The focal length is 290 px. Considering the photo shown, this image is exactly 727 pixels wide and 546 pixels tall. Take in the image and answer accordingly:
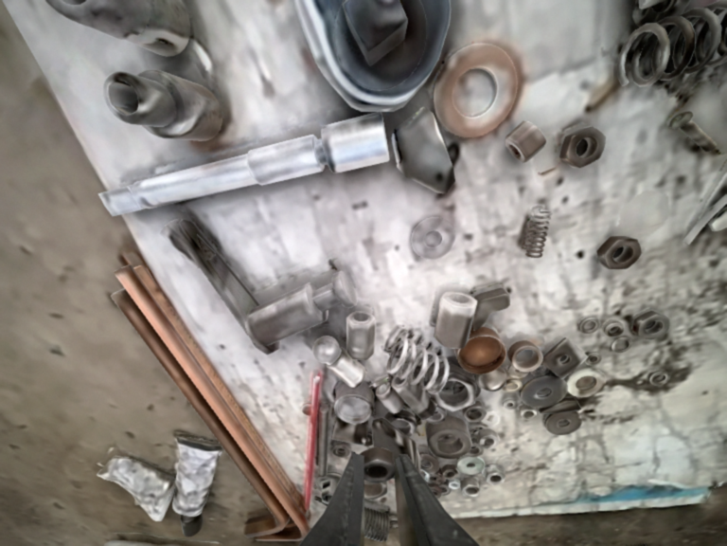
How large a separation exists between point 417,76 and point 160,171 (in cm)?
11.8

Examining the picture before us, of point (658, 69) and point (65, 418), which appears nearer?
point (658, 69)

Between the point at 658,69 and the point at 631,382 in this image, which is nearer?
the point at 658,69

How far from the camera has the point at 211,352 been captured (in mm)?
171

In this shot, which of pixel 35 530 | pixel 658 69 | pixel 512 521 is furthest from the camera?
pixel 35 530

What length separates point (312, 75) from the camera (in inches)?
4.47

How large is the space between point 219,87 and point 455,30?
0.094 m

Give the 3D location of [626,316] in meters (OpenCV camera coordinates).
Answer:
(0.132, 0.022, 0.145)

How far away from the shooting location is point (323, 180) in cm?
12.9

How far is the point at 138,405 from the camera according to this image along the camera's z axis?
7.62 inches

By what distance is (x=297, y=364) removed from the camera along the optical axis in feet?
0.559

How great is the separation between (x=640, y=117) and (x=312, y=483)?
28.0cm

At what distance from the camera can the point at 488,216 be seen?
13.0cm

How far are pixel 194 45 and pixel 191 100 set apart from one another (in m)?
0.032

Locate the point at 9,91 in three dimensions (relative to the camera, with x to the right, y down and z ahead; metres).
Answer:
(-0.152, -0.078, 0.123)

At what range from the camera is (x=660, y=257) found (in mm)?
133

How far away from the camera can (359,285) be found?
0.148m
